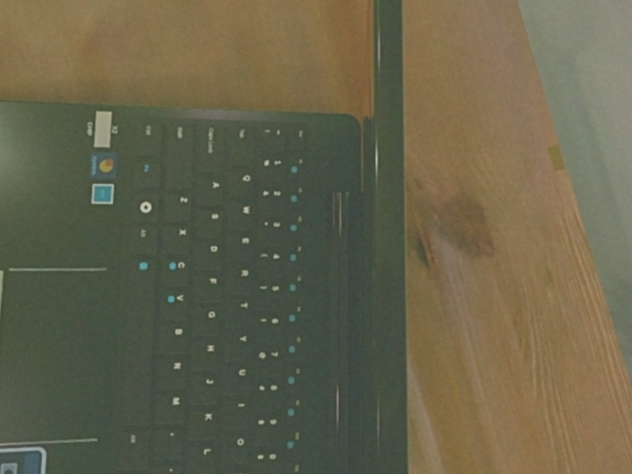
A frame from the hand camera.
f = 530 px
Input: what's the real distance point (x=309, y=207) to point (x=69, y=325)
In centimetres, please. Format: JSON
Output: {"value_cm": 13.6}
Input: depth of point (x=236, y=402)
In centimetres, please. Format: JSON
Output: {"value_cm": 28.8}
Input: depth from camera for point (x=289, y=306)
In centimetres, please. Format: JSON
Output: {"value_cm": 29.2}
Input: I'd like the distance from the camera to point (x=47, y=185). In centimetres, please. Format: JSON
Output: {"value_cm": 28.8}
Input: I'd like to know the distance between point (x=289, y=306) and point (x=57, y=251). In centimetres, please. Format: JSON
Output: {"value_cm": 12.3}
